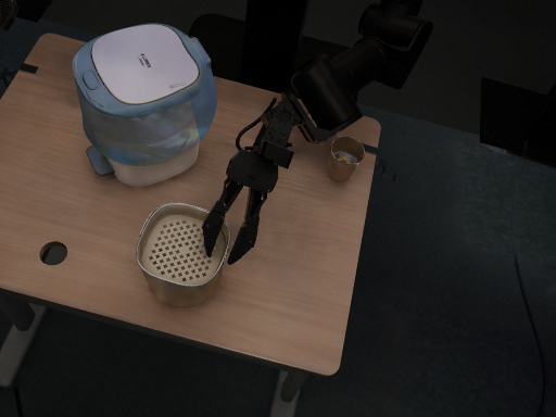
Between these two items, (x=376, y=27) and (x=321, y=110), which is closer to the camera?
(x=321, y=110)

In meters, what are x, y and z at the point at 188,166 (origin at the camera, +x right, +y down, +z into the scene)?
(-0.181, -0.084, 1.167)

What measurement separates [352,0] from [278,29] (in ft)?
3.703

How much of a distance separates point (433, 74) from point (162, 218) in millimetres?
1684

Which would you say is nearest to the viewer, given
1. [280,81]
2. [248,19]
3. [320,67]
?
[320,67]

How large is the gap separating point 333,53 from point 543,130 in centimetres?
87.4

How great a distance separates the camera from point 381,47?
1085mm

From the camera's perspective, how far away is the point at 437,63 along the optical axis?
93.90 inches

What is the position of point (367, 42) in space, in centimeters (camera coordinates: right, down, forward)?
(16.8, -31.1, 108.6)

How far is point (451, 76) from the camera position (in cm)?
235.8

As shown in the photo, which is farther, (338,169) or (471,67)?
(471,67)

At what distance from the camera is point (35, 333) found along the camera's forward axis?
161.1cm

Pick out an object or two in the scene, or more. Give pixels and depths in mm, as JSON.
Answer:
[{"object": "beige strainer bucket", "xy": [178, 300], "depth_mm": 992}, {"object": "perforated beige container", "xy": [144, 252], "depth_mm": 965}, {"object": "brown paper cup", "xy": [354, 147], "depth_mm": 1184}]

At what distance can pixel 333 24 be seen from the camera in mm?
2423

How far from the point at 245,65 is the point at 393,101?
801 millimetres

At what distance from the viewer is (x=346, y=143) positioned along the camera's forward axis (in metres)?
1.186

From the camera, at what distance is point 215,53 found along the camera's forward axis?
71.97 inches

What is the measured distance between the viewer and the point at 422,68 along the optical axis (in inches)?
92.86
